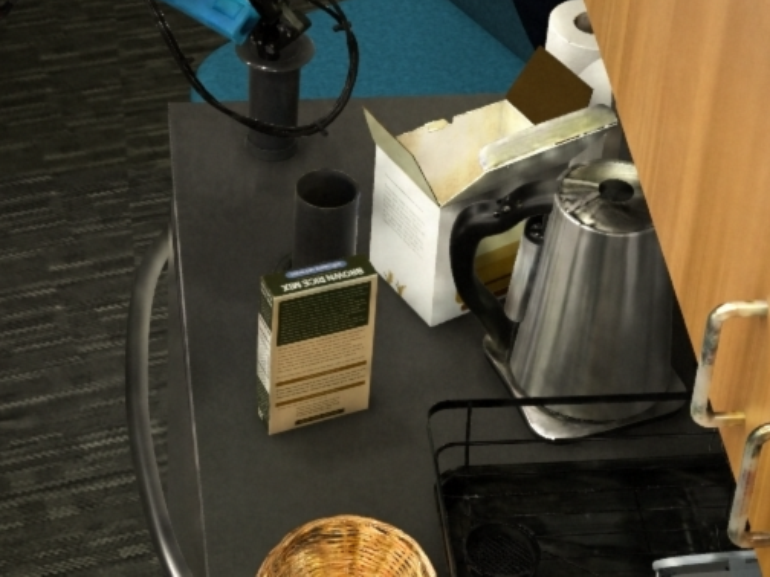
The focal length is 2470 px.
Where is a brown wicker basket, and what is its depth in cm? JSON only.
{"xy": [300, 567], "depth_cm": 218.2}
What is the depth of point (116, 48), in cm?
421.0
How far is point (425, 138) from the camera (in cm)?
248.0
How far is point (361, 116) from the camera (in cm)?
272.6
